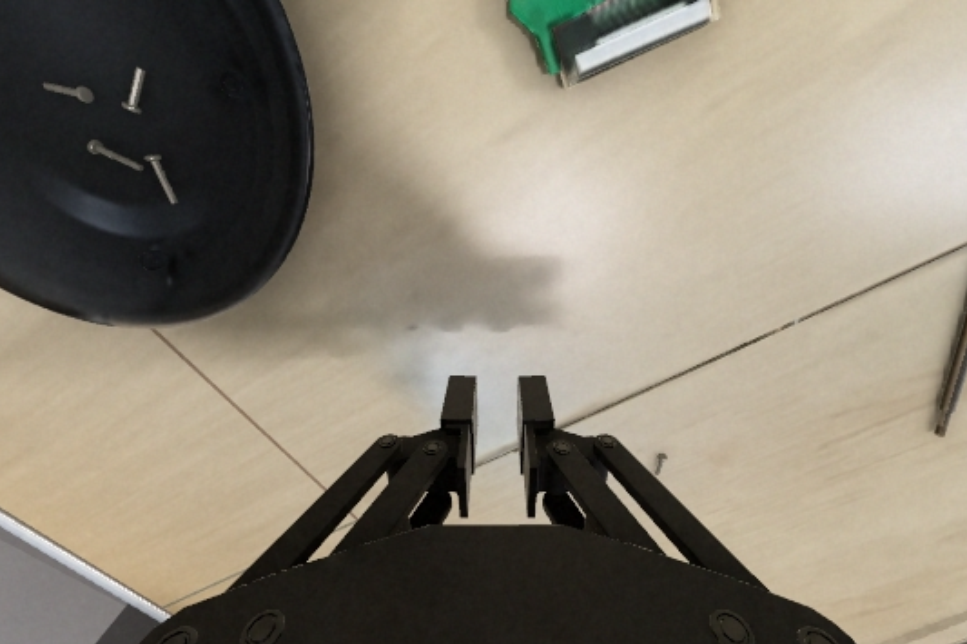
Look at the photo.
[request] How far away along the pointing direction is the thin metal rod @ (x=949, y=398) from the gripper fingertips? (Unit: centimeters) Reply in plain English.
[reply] Along the gripper's pointing direction, the thin metal rod @ (x=949, y=398) lies ahead of the fingertips by 4.5 centimeters.
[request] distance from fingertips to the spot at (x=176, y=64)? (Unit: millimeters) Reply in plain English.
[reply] The distance separating the spot at (x=176, y=64) from the fingertips is 144 millimeters.
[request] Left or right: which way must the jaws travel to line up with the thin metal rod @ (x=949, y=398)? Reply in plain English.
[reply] In this image, the thin metal rod @ (x=949, y=398) sits on the gripper's right.
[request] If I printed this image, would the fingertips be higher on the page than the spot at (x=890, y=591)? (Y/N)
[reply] Y.
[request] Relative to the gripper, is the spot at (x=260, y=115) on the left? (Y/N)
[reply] Y
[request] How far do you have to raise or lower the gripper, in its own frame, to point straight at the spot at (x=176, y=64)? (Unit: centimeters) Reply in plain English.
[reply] The gripper's vertical error to the spot at (x=176, y=64), expressed in its own frame, is 9.1 centimeters up.
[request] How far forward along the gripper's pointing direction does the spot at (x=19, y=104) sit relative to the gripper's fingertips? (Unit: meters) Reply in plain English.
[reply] Only counting the approach direction, the spot at (x=19, y=104) is forward of the fingertip plane by 0.048 meters.
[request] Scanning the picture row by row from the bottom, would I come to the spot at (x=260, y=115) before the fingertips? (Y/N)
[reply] N.
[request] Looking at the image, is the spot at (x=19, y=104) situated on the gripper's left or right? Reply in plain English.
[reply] Relative to my fingers, the spot at (x=19, y=104) is on my left.
